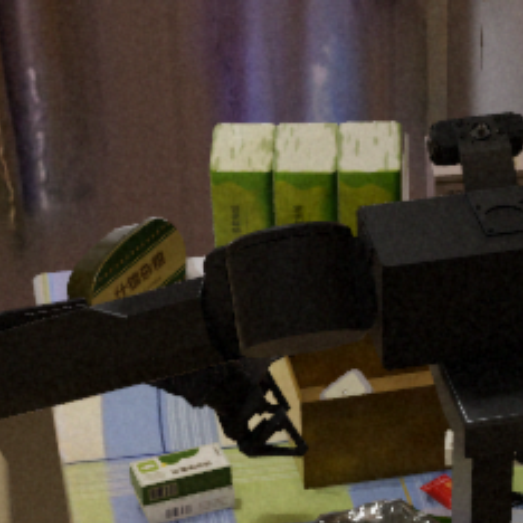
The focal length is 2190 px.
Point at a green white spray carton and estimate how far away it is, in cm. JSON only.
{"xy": [148, 481], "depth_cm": 266.1}
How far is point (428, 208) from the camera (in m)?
2.063
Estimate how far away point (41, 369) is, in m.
2.149
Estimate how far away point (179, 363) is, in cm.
208.5
